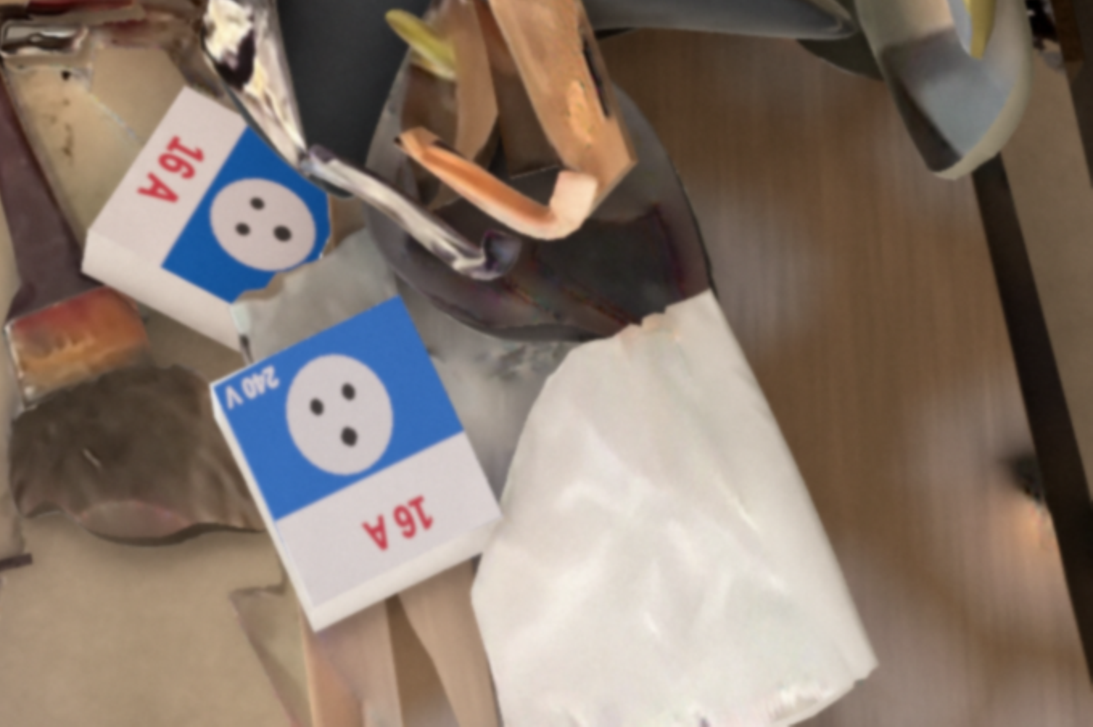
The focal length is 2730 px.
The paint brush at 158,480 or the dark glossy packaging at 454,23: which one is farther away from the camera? The paint brush.
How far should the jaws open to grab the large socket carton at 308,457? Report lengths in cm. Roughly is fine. 7 cm.
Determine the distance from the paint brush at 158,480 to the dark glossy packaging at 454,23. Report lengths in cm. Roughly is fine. 23 cm.
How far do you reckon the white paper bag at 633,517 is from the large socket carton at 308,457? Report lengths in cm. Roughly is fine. 10 cm.
